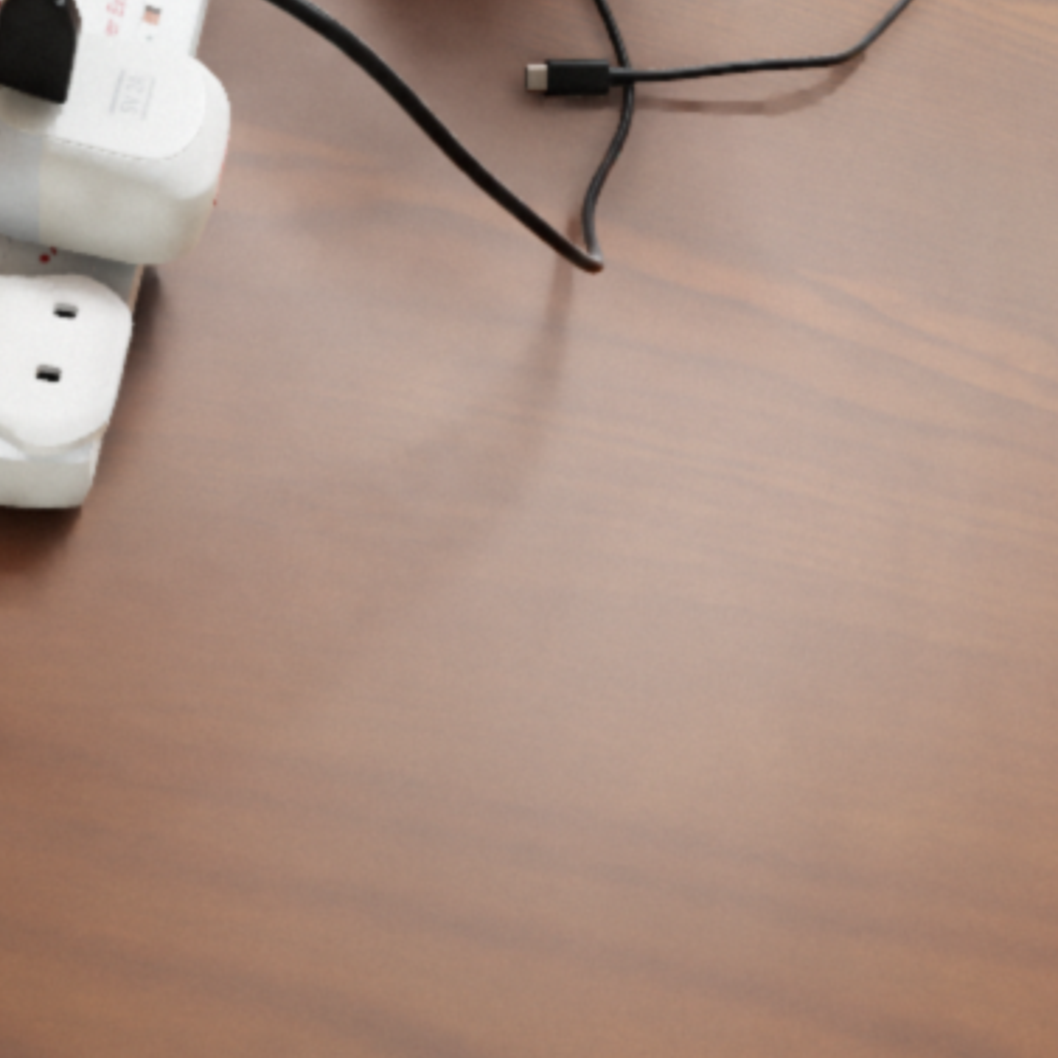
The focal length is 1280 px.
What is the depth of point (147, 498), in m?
0.314
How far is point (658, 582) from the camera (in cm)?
34.5
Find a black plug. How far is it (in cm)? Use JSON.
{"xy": [37, 29], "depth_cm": 27.0}
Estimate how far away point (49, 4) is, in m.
0.264
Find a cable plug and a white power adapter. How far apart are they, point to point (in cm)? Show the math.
Cable plug: at (593, 77), depth ≈ 42.7 cm
White power adapter: at (161, 102), depth ≈ 29.9 cm
Offset across the image ≈ 12.0 cm
Depth offset = 42.7 − 29.9 = 12.8 cm
Distance = √(offset across the image² + depth offset²) = √(12.0² + 12.8²) = 17.5 cm
